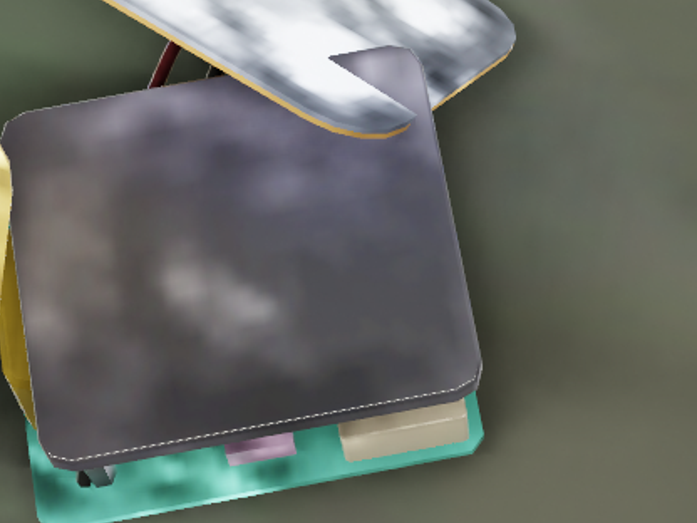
Query: Give the depth of the point at (349, 522) relative to the camera. (Unit: meters) Just the number.
Result: 0.290
Query: I'd like to know the distance between the point at (547, 265) and the point at (349, 522). (Unit: meters) Just the number.
Result: 0.035
Query: Distance of the point at (220, 429) from the lens in meters? Just the number.
Result: 0.273
Query: i need the depth for the point at (438, 34)
(Unit: meters) Just the number.
Result: 0.301
